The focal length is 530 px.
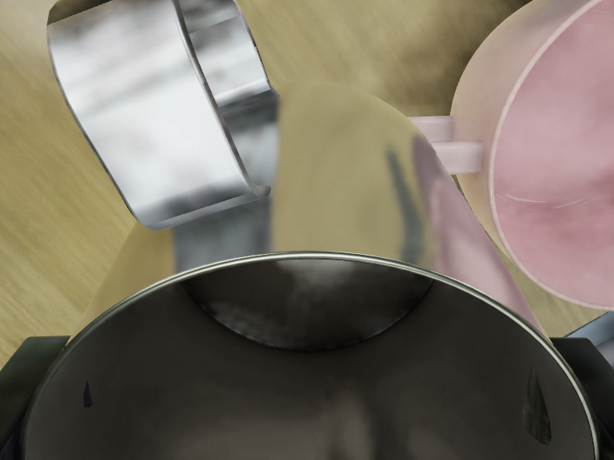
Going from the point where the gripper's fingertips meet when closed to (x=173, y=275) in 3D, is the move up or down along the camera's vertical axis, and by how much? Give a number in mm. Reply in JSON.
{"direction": "up", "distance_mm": 17}

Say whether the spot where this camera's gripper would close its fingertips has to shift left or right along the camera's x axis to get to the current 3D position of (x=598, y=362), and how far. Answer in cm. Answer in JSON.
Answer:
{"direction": "right", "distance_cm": 3.9}

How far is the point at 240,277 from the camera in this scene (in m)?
0.145

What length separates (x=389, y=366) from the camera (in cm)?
13.6

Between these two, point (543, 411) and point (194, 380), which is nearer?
point (543, 411)

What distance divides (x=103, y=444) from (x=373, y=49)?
219 millimetres

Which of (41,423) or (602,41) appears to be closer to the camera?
(41,423)

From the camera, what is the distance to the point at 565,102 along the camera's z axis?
0.850 ft

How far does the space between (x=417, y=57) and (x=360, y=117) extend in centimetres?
17.6

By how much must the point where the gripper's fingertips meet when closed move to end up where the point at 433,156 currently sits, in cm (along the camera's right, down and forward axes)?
(2.5, -3.6, 1.7)

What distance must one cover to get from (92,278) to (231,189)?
0.889 feet

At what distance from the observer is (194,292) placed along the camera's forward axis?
147 millimetres

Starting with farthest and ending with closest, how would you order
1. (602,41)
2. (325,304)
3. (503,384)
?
(602,41), (325,304), (503,384)

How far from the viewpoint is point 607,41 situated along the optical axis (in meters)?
0.250

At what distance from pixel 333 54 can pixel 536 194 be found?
0.419 feet

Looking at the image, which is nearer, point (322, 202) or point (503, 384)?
point (322, 202)

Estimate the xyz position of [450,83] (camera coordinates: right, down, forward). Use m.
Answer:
(0.071, -0.073, 0.263)

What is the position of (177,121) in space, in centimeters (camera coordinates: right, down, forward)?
(-1.2, -1.0, 5.0)

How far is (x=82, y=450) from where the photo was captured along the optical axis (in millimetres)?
78

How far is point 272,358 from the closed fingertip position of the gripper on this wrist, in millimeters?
62

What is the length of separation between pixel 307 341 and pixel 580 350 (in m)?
0.089

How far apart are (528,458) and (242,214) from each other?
58 mm

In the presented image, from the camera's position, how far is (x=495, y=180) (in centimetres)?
27.4

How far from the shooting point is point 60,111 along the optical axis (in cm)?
26.3

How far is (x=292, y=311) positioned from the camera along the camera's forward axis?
0.490 feet

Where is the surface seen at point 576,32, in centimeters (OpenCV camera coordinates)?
(12.5, -9.2, 24.8)

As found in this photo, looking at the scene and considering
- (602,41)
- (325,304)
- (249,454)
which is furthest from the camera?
(602,41)
